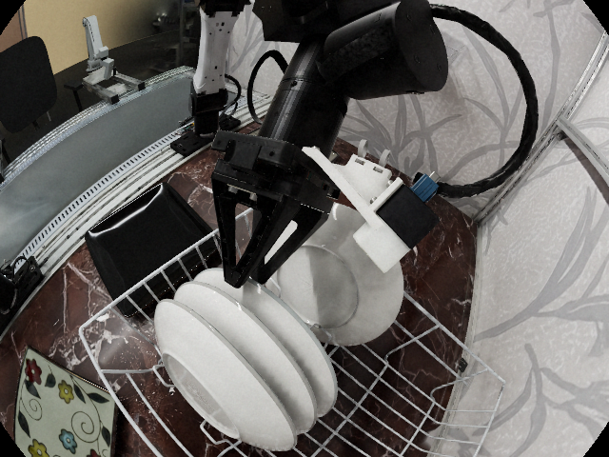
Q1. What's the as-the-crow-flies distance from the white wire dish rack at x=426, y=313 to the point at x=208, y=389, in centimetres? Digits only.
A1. 26.2

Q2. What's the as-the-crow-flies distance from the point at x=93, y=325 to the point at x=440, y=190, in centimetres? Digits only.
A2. 46.9

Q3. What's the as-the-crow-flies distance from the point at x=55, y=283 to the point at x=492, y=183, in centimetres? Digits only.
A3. 60.8

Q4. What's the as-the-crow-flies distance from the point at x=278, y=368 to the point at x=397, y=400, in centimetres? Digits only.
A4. 26.9

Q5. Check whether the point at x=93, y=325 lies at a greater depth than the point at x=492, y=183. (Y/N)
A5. Y

